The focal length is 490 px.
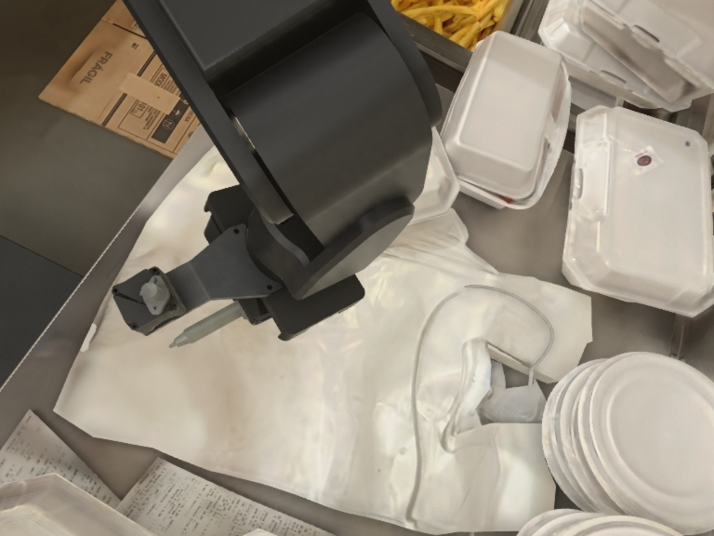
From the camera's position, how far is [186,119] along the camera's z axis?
4.656ft

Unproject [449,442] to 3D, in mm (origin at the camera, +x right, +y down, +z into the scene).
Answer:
(80, 151, 422)

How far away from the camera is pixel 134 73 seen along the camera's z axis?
1432mm

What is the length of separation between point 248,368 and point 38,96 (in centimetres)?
133.3

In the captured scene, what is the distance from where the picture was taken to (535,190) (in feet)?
1.653

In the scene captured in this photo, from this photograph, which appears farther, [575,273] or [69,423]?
[575,273]

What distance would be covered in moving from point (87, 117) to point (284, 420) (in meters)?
1.288

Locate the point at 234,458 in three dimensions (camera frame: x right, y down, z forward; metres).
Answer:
(-0.103, 0.160, 0.408)

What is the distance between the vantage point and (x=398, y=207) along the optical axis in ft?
0.735

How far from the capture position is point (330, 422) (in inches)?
16.56

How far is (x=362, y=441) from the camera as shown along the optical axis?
1.370 ft

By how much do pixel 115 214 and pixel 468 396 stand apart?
116.0 centimetres

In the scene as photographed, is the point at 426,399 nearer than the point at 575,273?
Yes

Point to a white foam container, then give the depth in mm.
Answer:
(515, 86), 530 mm

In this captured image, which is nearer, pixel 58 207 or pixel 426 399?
pixel 426 399

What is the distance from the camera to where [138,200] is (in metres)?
1.321

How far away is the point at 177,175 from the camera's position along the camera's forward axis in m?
0.499

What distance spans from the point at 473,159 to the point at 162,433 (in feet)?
1.263

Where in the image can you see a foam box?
[636,247]
